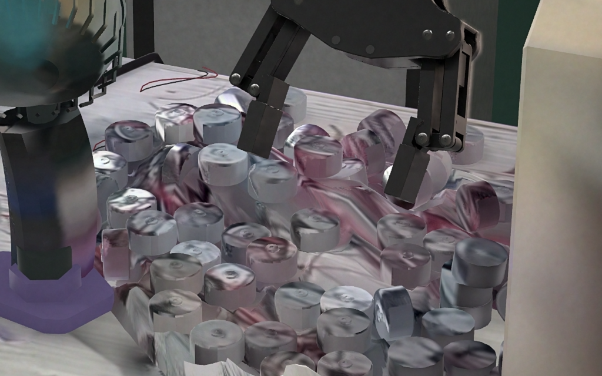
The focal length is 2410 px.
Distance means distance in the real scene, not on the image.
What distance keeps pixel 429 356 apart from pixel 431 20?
151 millimetres

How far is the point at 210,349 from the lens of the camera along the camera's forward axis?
104.9cm

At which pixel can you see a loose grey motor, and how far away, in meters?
[117,252], 1.119 meters

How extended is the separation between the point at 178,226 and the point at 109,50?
144 mm

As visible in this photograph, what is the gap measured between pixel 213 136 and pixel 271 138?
0.173 meters

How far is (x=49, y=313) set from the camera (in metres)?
1.092

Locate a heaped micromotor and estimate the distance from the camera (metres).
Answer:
[491,263], 1.083 metres

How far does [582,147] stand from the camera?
796 mm

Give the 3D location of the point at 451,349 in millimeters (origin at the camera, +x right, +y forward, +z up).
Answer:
(66, 1063, -71)

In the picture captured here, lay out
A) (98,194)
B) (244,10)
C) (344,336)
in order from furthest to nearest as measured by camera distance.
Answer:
(244,10)
(98,194)
(344,336)

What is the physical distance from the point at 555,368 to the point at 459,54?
183mm

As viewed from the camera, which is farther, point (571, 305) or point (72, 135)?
point (72, 135)

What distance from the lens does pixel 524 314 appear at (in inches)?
32.80

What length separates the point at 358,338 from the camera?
3.458 ft

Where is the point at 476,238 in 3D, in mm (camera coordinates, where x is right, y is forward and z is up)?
(80, 1100, -23)

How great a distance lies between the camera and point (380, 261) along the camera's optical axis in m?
1.135

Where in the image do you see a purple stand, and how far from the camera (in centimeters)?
(92, 294), 110.8 centimeters

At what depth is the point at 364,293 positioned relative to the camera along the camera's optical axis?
1.090m

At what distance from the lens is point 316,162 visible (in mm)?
1178

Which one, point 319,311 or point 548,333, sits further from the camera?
point 319,311
